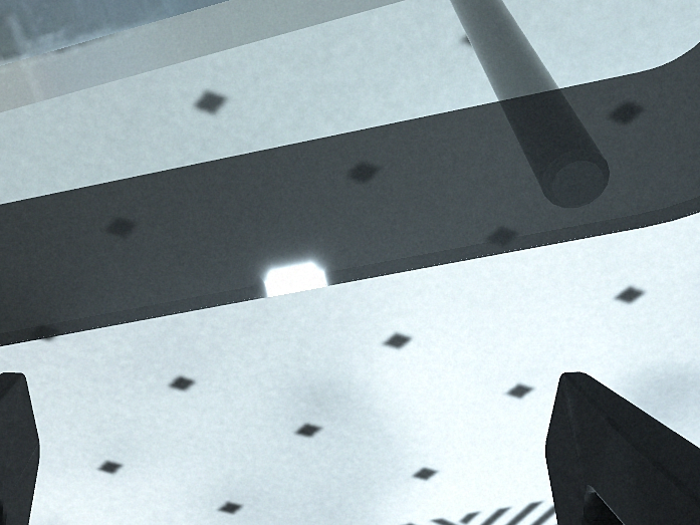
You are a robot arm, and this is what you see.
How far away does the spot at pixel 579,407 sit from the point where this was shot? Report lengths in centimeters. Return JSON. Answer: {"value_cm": 10.6}
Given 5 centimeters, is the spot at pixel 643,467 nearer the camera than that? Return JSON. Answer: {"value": false}
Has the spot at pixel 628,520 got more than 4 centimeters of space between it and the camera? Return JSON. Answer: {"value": true}
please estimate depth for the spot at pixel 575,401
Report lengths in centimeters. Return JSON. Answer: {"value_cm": 10.7}
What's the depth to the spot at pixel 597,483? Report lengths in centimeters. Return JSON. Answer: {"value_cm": 10.0}
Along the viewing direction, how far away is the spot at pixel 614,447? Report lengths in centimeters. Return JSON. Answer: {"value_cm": 9.5}
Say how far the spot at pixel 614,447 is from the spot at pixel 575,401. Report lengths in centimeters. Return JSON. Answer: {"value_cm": 1.2}
